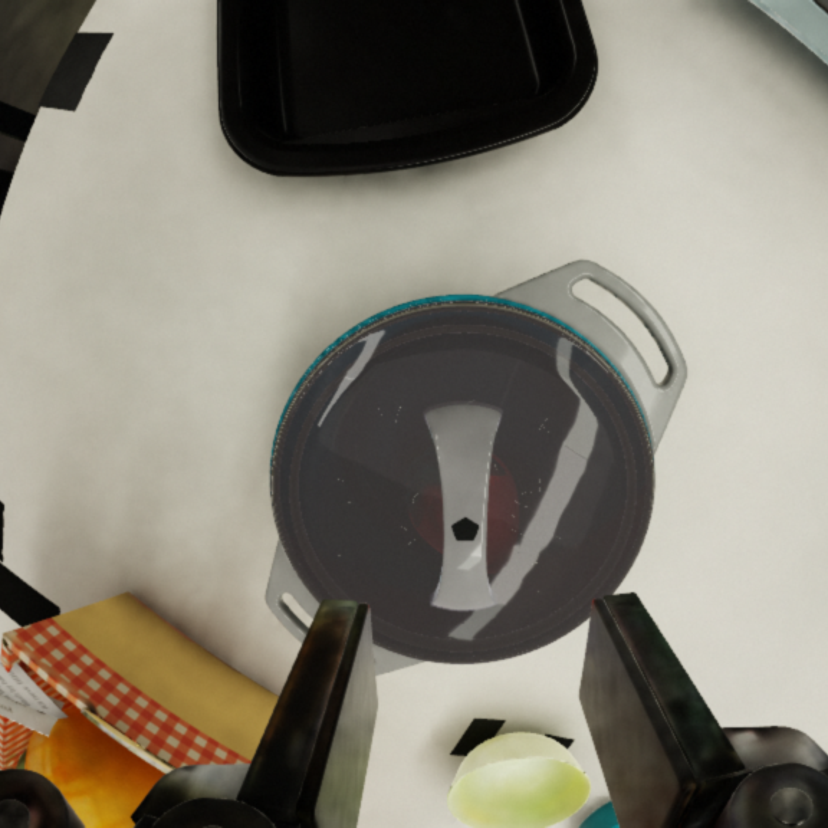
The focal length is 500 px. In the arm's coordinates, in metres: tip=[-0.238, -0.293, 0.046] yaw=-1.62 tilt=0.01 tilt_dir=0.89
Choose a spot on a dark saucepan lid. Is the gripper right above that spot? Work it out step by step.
Dark saucepan lid: pixel (396, 502)
Spot straight below the gripper: (472, 524)
Gap right in the picture ≈ -0.020 m
Gap up in the picture ≈ 0.002 m
Picture right, in the arm's axes = (cos(yaw), sin(yaw)) = (cos(-1.62), sin(-1.62)) = (-0.049, -0.999)
Picture up, in the arm's axes = (-sin(yaw), cos(yaw)) = (0.999, -0.049)
Move = gap right · picture right + gap up · picture up = -0.020 · (-0.049, -0.999) + 0.002 · (0.999, -0.049) = (0.003, 0.020) m
Target = tip + move = (-0.238, -0.293) + (0.003, 0.020) = (-0.235, -0.273) m
Distance to move = √(0.003² + 0.020²) = 0.02022 m
Lined up (within 0.02 m)? 0.02022 ≥ 0.02, so no
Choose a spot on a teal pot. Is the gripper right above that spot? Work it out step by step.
Teal pot: pixel (561, 305)
Spot straight below the gripper: (472, 524)
Gap right in the picture ≈ 0.023 m
Gap up in the picture ≈ 0.053 m
Picture right, in the arm's axes = (cos(yaw), sin(yaw)) = (cos(-1.62), sin(-1.62)) = (-0.049, -0.999)
Picture up, in the arm's axes = (-sin(yaw), cos(yaw)) = (0.999, -0.049)
Move = gap right · picture right + gap up · picture up = 0.023 · (-0.049, -0.999) + 0.053 · (0.999, -0.049) = (0.052, -0.026) m
Target = tip + move = (-0.238, -0.293) + (0.052, -0.026) = (-0.186, -0.319) m
Distance to move = √(0.052² + (-0.026)²) = 0.058 m
Lined up (within 0.02 m)? 0.058 ≥ 0.02, so no
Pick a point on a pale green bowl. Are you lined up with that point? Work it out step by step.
Pale green bowl: pixel (489, 774)
Spot straight below the gripper: (472, 524)
Gap right in the picture ≈ 0.018 m
Gap up in the picture ≈ -0.214 m
Picture right, in the arm's axes = (cos(yaw), sin(yaw)) = (cos(-1.62), sin(-1.62)) = (-0.049, -0.999)
Picture up, in the arm's axes = (-sin(yaw), cos(yaw)) = (0.999, -0.049)
Move = gap right · picture right + gap up · picture up = 0.018 · (-0.049, -0.999) + (-0.214) · (0.999, -0.049) = (-0.215, -0.007) m
Target = tip + move = (-0.238, -0.293) + (-0.215, -0.007) = (-0.453, -0.300) m
Distance to move = √((-0.215)² + (-0.007)²) = 0.215 m
Lined up (within 0.02 m)? 0.215 ≥ 0.02, so no
